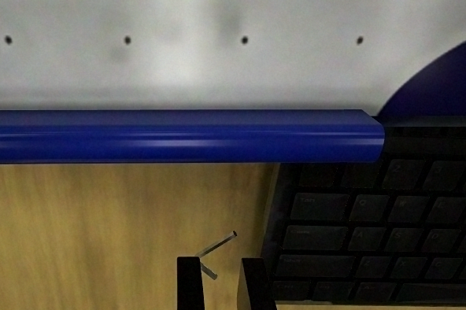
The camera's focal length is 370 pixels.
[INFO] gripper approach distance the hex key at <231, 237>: 0.7 centimetres.
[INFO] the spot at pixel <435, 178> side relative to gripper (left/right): Right.
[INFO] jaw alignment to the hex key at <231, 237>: 0.4 centimetres to the right, 1.3 centimetres up.
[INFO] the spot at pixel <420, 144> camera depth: 16.0 centimetres.
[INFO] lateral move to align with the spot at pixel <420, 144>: 9.1 centimetres to the right.
